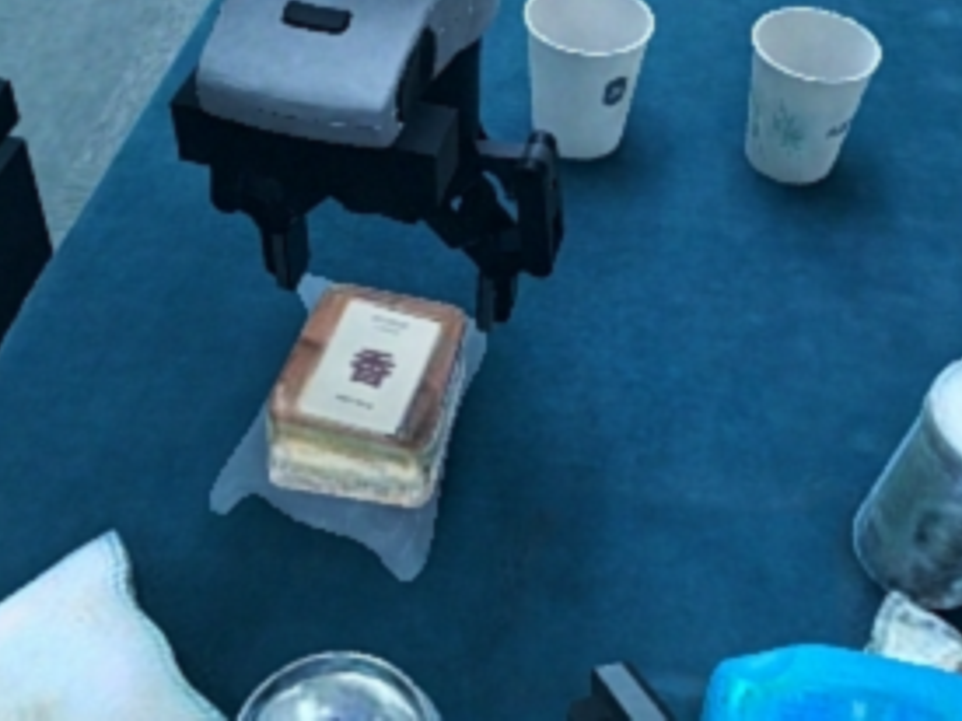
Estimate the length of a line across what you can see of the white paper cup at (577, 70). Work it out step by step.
True size: about 5.9 cm
Endpoints: (532, 70), (639, 70)
Size in pixels = 639 - 532 = 107 px
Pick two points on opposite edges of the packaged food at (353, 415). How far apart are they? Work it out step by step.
True size: about 8.0 cm
Endpoints: (273, 386), (447, 450)
Size in pixels = sqrt((447 - 273)^2 + (450 - 386)^2) = 185 px
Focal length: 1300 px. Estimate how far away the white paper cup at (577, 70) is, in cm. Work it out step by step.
Depth = focal length * true size / size in pixels = 1300 * 5.9 / 107 = 71.7 cm
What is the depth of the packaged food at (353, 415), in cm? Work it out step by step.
Depth = focal length * true size / size in pixels = 1300 * 8.0 / 185 = 56.2 cm
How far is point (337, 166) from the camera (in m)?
0.43
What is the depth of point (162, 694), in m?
0.47
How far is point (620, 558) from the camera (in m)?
0.56
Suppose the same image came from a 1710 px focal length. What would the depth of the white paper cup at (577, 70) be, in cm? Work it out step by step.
Depth = focal length * true size / size in pixels = 1710 * 5.9 / 107 = 94.3 cm
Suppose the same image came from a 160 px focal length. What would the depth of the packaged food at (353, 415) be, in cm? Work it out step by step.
Depth = focal length * true size / size in pixels = 160 * 8.0 / 185 = 6.9 cm
